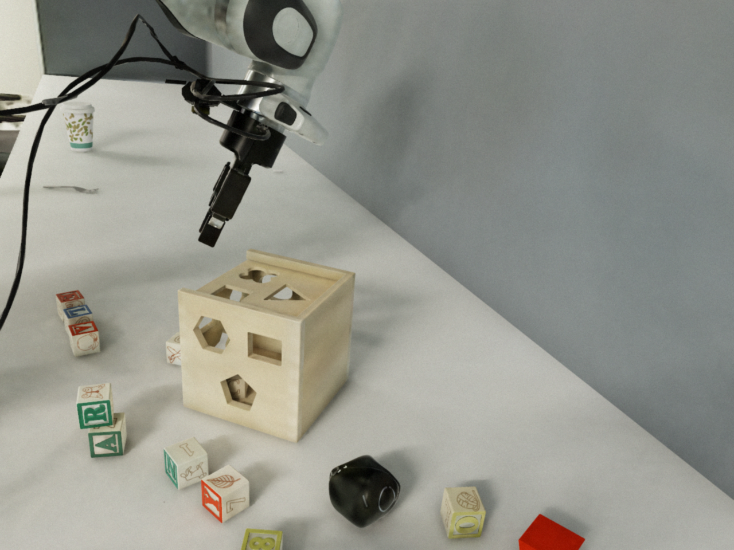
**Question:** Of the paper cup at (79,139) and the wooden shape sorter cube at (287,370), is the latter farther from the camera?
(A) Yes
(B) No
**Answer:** B

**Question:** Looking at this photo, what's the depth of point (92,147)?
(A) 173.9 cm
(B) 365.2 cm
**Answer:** A

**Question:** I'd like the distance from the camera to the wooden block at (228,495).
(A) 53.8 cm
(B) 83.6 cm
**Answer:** A

